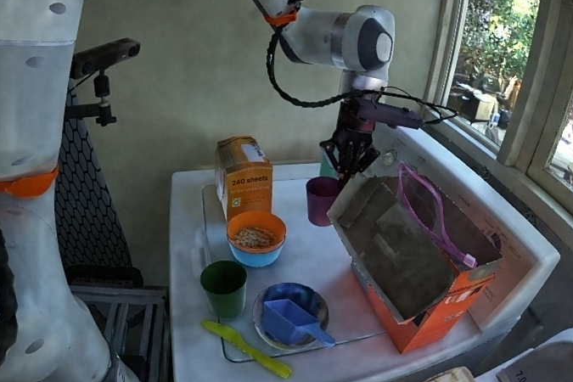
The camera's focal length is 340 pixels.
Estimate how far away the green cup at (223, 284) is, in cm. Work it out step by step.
Physical size ≈ 10.0 cm
Edges: (223, 260), (223, 318)
Size in the image = 318 - 260 = 58 px
Distance from the camera = focal length * physical size / size in the image = 340 * 10.0 / 58 = 58.6 cm
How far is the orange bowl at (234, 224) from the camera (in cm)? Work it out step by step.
Physical size ≈ 11.9 cm
Edges: (226, 231), (286, 231)
Size in the image = 286 - 226 = 60 px
Distance from the camera = focal length * physical size / size in the image = 340 * 11.9 / 60 = 67.4 cm
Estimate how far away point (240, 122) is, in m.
0.975
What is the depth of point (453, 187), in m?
0.663
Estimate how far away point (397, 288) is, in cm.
43.2
